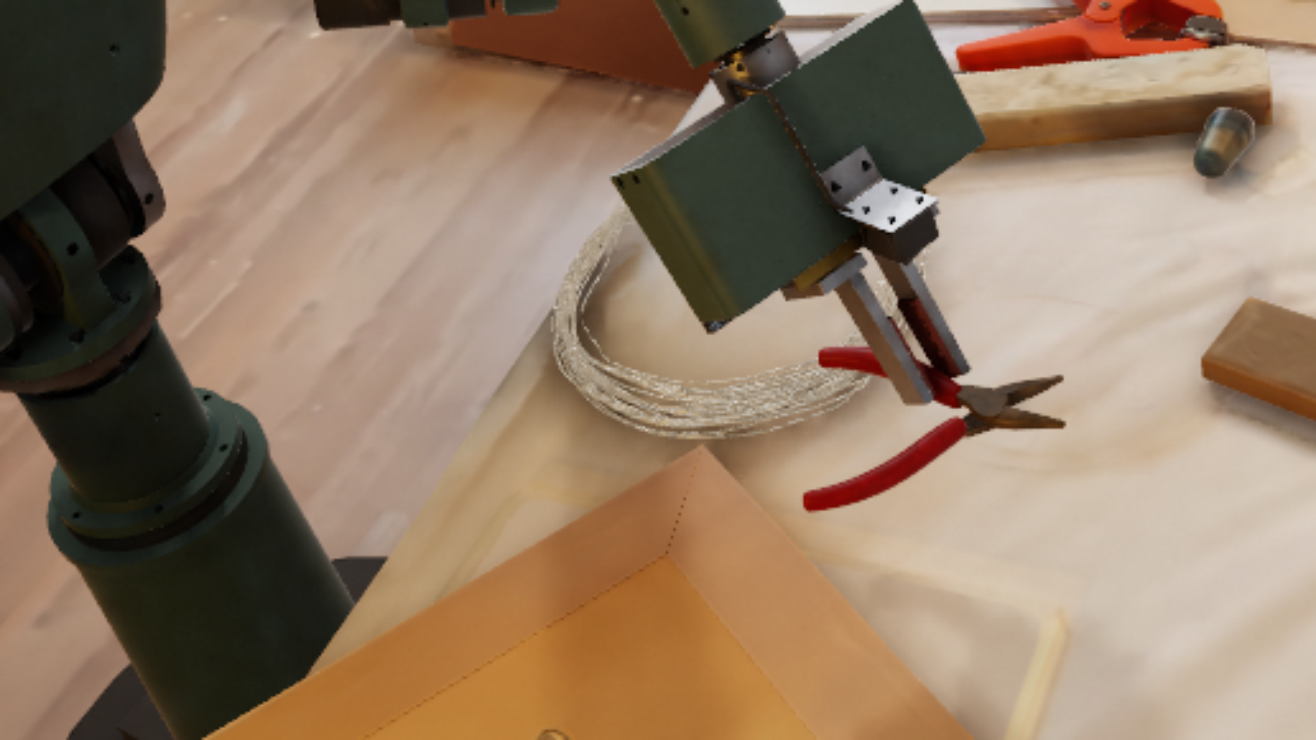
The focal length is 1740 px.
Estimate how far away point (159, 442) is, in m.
1.186
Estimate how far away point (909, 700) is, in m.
0.708
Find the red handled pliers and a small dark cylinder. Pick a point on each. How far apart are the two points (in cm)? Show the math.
Red handled pliers: pixel (985, 409), depth ≈ 74.5 cm
Small dark cylinder: pixel (1212, 154), depth ≈ 93.4 cm
Difference across the image ≈ 18.1 cm
Depth difference = 93.4 − 74.5 = 18.9 cm
Distance = √(difference across the image² + depth difference²) = √(18.1² + 18.9²) = 26.2 cm
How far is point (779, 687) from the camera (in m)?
0.724
